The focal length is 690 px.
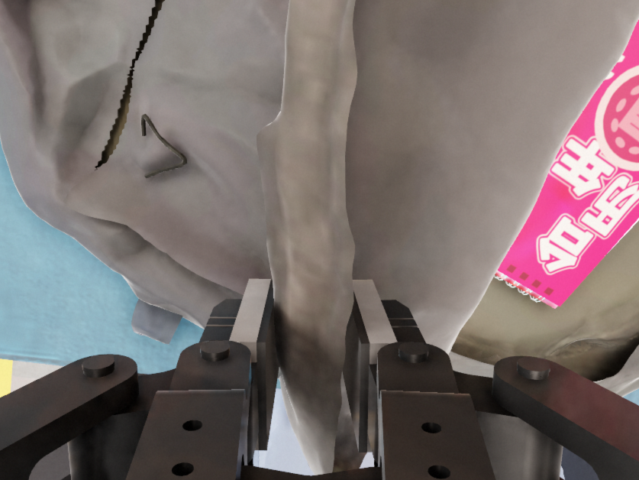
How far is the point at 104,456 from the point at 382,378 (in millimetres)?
45

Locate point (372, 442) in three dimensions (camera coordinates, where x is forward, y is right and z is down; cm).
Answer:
(12.1, 0.9, 3.5)

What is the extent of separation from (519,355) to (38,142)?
294 millimetres

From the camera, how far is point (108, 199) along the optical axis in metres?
0.337

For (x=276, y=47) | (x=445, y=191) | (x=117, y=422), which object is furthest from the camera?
(x=276, y=47)

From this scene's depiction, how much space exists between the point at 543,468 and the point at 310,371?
0.163 ft

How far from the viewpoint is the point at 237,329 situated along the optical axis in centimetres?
12.8

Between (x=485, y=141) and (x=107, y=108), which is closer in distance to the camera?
(x=485, y=141)

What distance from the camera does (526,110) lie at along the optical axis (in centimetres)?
18.9

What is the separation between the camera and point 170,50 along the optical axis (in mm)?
321

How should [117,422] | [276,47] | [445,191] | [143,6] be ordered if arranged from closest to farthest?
[117,422] → [445,191] → [276,47] → [143,6]

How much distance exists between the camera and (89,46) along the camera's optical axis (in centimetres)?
33.3

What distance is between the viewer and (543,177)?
217 millimetres

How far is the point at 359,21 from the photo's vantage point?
0.438ft

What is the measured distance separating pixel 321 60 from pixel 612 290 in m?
0.342

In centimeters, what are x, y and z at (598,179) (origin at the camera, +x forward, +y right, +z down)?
(35.2, 14.1, -3.1)

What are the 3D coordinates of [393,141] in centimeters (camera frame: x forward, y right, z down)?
(15.4, 1.7, -2.2)

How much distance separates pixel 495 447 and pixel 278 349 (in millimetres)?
54

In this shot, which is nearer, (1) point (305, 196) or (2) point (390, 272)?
(1) point (305, 196)

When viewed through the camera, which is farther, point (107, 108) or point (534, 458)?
point (107, 108)

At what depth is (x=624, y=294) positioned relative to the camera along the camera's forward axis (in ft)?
1.329

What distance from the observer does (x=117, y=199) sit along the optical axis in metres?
0.338

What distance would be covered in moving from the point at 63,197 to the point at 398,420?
0.960 feet
